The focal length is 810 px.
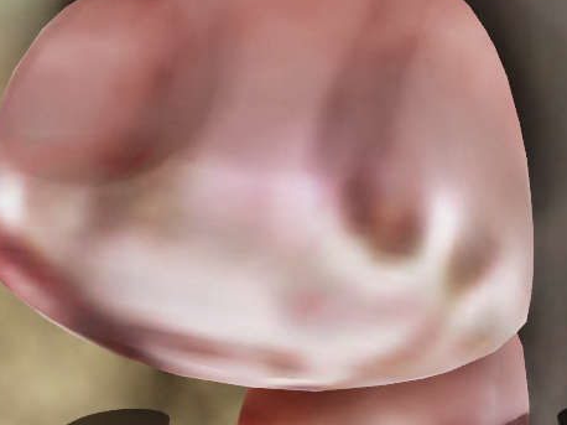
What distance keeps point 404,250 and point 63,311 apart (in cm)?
8.1

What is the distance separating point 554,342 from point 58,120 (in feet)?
0.460

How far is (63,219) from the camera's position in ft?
0.610

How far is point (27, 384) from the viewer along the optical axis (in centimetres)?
24.4

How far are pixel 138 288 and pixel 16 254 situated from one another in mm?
30

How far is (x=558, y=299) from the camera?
8.50 inches

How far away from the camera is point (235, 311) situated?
7.23 inches

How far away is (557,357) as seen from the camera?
21.9 cm

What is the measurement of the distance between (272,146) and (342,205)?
0.021 meters

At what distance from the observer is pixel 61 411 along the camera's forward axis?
244 mm

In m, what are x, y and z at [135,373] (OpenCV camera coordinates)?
(-0.041, 0.045, 0.239)

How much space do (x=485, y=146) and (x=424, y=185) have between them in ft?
0.070

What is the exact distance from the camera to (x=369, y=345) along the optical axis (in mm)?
182

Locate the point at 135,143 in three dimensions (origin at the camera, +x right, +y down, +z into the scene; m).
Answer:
(-0.033, -0.016, 0.192)

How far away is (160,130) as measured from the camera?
19.1cm

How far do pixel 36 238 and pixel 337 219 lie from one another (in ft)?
0.221

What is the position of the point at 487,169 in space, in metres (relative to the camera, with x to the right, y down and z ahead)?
(0.046, -0.010, 0.180)

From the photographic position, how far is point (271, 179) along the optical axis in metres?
0.179
